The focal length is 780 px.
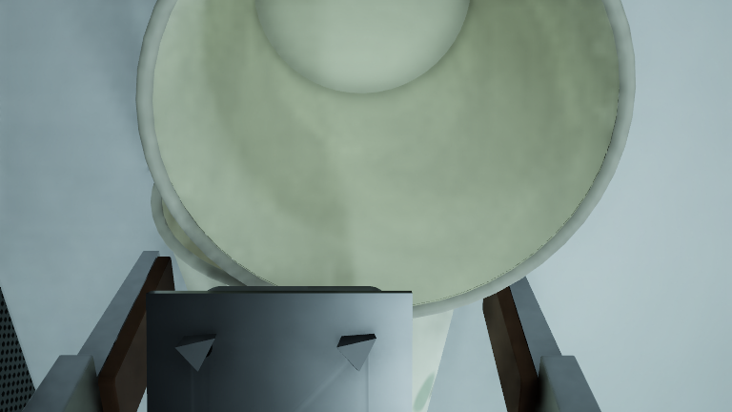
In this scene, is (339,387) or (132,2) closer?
(339,387)

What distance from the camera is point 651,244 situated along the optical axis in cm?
23.1

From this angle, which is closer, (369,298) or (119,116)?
(369,298)

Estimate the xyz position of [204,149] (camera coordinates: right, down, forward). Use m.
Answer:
(-0.028, -0.010, 0.136)

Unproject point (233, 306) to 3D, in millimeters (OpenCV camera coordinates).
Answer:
(-13, 10, 79)

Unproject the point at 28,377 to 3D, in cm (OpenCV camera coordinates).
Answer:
(-12.2, 6.2, 28.2)

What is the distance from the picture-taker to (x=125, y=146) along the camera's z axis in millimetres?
207

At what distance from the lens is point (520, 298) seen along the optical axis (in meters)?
0.17

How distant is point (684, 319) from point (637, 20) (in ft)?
0.33

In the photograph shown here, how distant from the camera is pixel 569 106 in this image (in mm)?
135

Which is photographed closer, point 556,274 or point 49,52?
point 49,52

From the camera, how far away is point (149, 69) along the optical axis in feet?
0.36

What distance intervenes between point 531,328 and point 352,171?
0.05 meters

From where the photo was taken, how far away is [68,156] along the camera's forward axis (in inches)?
8.16

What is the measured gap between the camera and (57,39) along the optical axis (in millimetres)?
191

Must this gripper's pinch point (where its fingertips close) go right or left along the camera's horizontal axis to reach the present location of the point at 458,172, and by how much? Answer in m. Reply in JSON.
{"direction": "right", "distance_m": 0.028}

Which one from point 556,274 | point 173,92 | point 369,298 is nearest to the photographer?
point 369,298

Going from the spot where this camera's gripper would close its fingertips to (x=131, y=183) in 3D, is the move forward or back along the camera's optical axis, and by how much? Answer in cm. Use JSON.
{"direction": "forward", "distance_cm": 2.5}

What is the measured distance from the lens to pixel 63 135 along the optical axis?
204 millimetres

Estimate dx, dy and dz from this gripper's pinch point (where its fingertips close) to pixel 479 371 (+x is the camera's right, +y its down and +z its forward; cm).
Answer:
(4.6, 3.5, 6.6)

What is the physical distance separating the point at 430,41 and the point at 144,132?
0.310ft

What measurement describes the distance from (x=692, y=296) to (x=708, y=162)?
0.05 m

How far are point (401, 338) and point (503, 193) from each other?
0.07m

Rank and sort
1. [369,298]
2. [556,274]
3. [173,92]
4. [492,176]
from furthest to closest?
[556,274]
[492,176]
[173,92]
[369,298]

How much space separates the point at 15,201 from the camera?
0.21 metres

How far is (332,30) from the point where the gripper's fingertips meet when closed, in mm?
60

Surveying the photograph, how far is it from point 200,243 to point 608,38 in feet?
0.23
